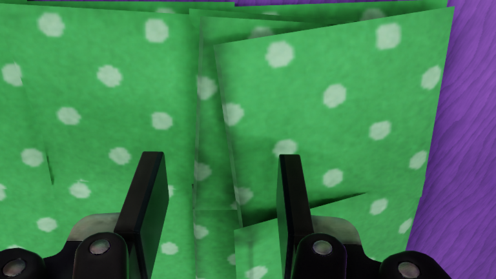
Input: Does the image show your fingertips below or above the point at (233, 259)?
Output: The fingertips appear above the point at (233, 259) in the image.
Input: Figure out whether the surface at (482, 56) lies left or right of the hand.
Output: The answer is right.
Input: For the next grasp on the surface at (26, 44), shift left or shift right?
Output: My answer: left.
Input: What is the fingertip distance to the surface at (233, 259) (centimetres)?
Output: 7.0 cm in a straight line.
